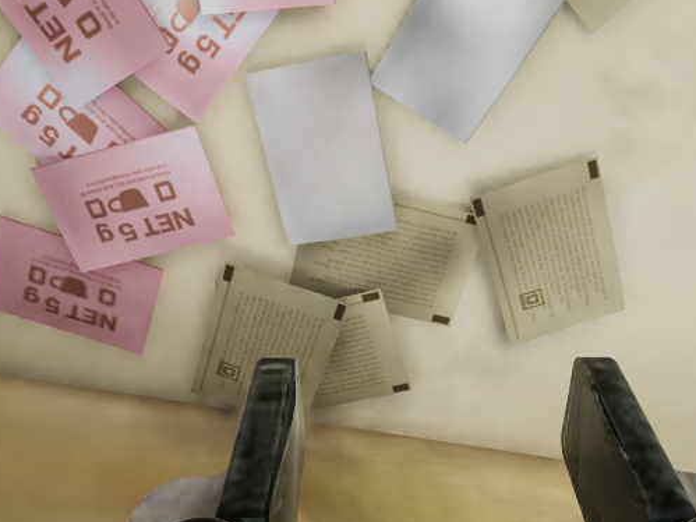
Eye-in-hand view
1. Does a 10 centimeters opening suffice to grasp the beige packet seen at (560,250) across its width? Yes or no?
yes
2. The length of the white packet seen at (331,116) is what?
5.7 centimeters, roughly.
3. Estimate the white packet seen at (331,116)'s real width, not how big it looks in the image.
It measures about 3.9 centimeters.
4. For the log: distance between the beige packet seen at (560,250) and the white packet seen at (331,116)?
My estimate is 9.2 centimeters.
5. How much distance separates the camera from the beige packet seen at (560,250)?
Around 23.5 centimeters.
